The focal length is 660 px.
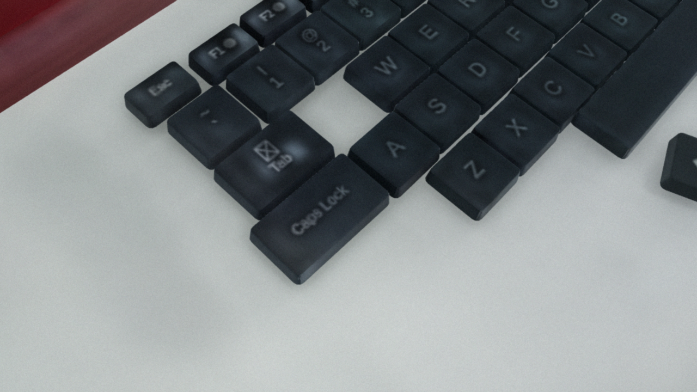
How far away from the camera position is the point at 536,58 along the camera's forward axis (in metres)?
0.171

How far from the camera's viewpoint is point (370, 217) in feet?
0.479

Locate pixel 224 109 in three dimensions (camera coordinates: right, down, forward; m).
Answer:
(-0.029, -0.020, 0.154)

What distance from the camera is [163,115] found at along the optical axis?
15.5cm

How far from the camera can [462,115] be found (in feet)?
0.519

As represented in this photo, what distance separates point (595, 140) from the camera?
0.162 meters

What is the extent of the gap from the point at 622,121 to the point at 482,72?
0.036m

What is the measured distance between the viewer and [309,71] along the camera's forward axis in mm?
163

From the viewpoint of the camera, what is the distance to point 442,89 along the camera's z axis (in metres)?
0.162

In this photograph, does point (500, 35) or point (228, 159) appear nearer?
point (228, 159)

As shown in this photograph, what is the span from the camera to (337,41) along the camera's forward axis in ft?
0.548

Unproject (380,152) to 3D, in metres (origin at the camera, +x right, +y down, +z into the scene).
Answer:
(0.007, -0.010, 0.152)

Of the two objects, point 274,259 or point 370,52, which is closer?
point 274,259

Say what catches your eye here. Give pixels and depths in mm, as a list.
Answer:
- space bar keycap (633, 98): 164 mm

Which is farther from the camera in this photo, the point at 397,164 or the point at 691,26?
the point at 691,26

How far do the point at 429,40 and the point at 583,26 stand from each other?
4.2cm

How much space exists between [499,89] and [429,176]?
31 millimetres
